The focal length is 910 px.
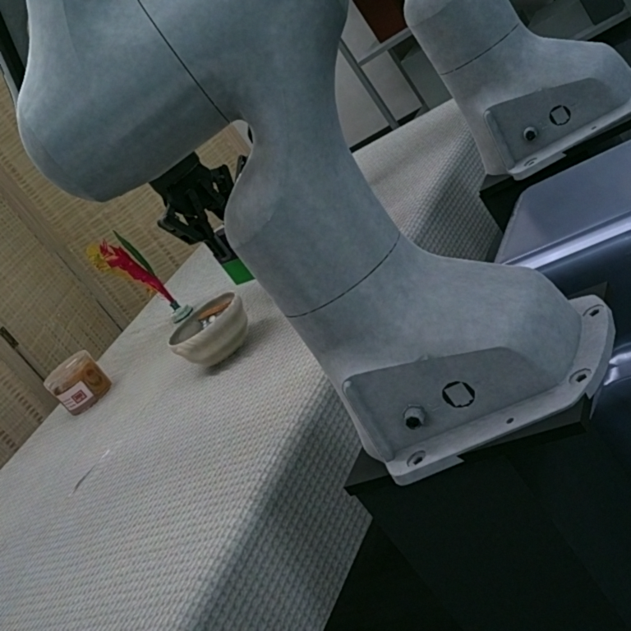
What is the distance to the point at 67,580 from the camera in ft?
3.008

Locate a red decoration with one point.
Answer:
(99, 254)

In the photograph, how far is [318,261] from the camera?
638 millimetres

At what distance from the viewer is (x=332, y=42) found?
2.034ft

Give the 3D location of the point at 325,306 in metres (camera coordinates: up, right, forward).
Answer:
(0.006, 0.007, 0.653)

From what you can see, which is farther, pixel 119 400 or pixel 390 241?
pixel 119 400

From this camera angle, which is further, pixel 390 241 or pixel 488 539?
pixel 488 539

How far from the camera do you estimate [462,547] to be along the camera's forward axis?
72.6cm

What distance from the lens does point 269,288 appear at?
670mm

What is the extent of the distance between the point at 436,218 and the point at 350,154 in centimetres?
57.8

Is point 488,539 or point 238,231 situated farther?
point 488,539

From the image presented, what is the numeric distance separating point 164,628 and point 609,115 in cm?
71.1

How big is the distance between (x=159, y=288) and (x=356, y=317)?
89.0cm

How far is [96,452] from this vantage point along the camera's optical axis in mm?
1205

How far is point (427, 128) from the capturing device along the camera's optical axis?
1.539 metres

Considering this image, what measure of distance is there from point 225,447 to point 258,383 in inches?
4.55

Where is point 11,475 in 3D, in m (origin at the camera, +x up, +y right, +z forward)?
(-0.241, -0.460, 1.373)

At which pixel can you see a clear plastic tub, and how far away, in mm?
[71, 395], 1396 mm

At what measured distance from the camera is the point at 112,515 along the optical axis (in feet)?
3.236
